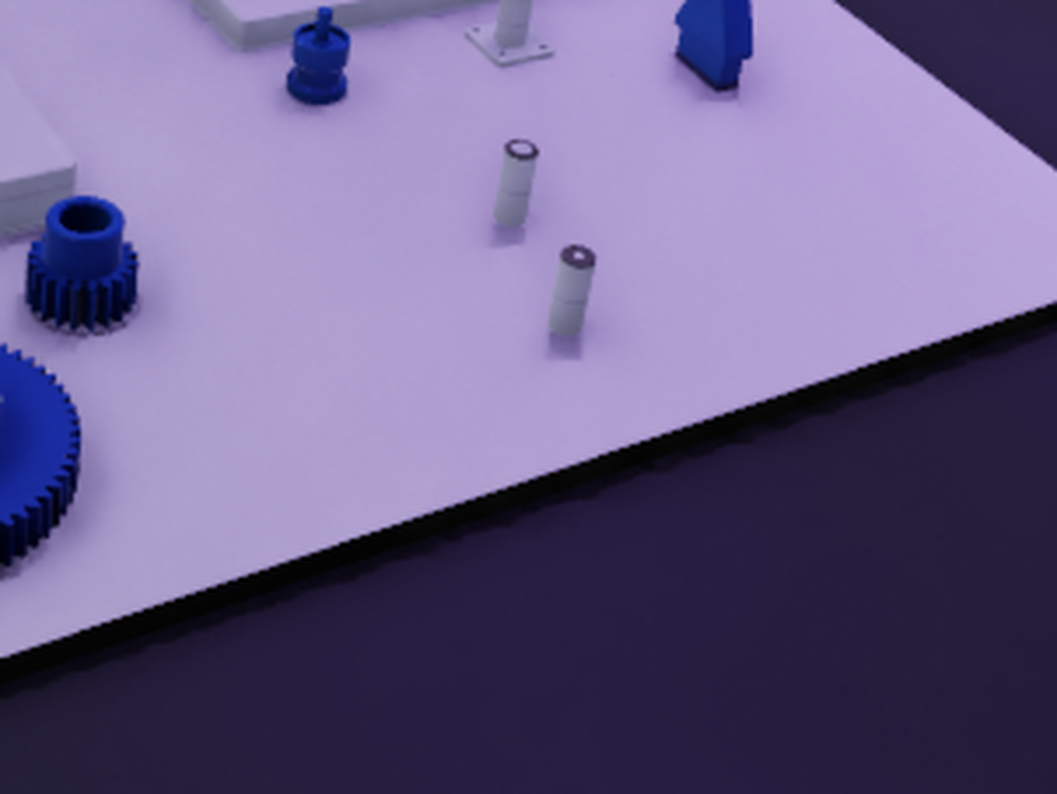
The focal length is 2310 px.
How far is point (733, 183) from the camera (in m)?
0.551
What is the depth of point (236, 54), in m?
0.564
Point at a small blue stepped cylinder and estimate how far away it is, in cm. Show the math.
Pixel: (313, 75)
Edge pixels: (314, 104), (324, 7)
Size in the image = √((324 - 314)² + (104 - 7)²) = 98 px
True size ≈ 2.4 cm
Distance = focal length · true size / size in the image = 2310 · 2.4 / 98 = 56.6 cm
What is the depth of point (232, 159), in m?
0.526
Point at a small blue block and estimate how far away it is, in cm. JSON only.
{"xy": [719, 5], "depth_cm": 57.6}
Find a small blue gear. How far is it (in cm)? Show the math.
Pixel: (61, 274)
Edge pixels: (82, 196), (82, 324)
Size in the image = 324 - 196 = 128 px
True size ≈ 2.6 cm
Distance = focal length · true size / size in the image = 2310 · 2.6 / 128 = 46.9 cm
